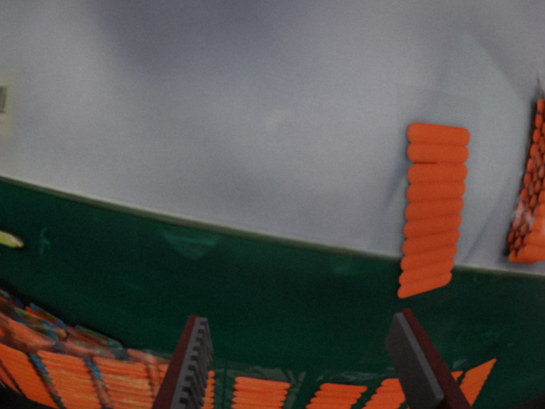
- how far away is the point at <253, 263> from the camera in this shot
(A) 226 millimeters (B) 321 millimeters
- A
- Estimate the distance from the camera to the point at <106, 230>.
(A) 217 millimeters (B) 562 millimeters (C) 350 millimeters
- A
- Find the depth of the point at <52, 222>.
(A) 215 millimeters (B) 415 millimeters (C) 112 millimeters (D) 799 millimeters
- A
